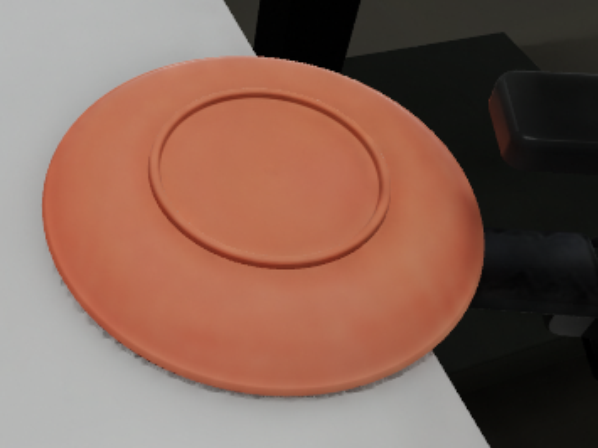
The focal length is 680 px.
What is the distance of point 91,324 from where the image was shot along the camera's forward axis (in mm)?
124

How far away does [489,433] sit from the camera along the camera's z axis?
0.95m

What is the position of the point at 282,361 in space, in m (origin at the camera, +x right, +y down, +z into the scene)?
(-0.003, 0.024, 0.121)

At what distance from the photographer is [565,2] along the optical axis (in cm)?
173.3

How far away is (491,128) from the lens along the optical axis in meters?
1.05

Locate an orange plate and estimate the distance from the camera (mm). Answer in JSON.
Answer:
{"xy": [329, 250], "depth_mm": 133}

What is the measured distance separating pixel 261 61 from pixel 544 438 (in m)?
0.92

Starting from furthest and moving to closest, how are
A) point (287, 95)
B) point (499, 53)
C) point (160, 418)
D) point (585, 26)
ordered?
point (585, 26) > point (499, 53) > point (287, 95) > point (160, 418)

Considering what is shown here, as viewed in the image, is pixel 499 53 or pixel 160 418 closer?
pixel 160 418

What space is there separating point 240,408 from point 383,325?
3.1 centimetres

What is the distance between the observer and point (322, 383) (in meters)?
0.12

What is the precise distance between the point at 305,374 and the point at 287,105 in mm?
68

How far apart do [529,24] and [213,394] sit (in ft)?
5.55

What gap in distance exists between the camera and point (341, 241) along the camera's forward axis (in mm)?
137

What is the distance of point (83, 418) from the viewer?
11.3 centimetres

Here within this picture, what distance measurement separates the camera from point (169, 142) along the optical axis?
147mm

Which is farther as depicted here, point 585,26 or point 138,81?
point 585,26

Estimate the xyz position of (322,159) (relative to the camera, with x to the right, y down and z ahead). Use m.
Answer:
(0.005, -0.015, 0.152)
